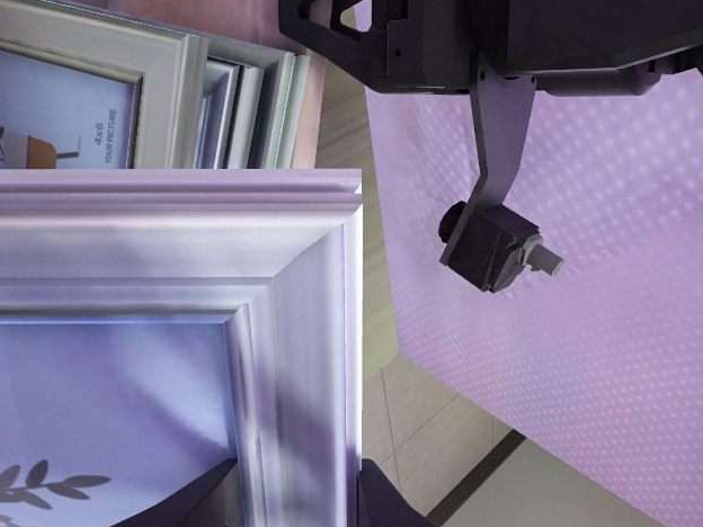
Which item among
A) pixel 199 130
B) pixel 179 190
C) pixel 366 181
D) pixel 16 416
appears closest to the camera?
pixel 179 190

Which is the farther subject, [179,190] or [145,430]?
[145,430]

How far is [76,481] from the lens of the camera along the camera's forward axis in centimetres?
13.6

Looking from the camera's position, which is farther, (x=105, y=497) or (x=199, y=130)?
(x=199, y=130)

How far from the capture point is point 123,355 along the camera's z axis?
122 mm

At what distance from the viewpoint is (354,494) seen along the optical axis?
12.3 centimetres

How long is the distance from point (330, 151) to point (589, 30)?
1.261 ft

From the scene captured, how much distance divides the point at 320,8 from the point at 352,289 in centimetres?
19.7

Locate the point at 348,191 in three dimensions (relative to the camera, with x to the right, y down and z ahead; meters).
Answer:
(0.000, -0.013, 0.107)

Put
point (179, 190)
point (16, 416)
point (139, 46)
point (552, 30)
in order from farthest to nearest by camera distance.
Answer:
1. point (139, 46)
2. point (552, 30)
3. point (16, 416)
4. point (179, 190)

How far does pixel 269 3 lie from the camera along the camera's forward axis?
0.269 metres

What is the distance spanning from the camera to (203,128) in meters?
0.253

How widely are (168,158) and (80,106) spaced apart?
50 millimetres

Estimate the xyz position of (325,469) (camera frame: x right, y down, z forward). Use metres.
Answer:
(-0.005, 0.042, 0.125)

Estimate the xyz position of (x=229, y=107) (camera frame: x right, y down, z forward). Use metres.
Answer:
(-0.048, -0.061, 0.239)

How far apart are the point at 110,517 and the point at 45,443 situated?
0.024 meters

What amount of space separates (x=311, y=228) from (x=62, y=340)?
0.058 m

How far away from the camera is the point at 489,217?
0.222 metres

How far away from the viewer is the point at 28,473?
0.135m

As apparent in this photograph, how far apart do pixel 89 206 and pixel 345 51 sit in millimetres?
155

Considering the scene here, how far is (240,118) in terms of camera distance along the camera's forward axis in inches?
9.85

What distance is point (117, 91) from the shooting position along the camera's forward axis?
0.245m

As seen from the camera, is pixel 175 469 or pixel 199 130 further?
pixel 199 130
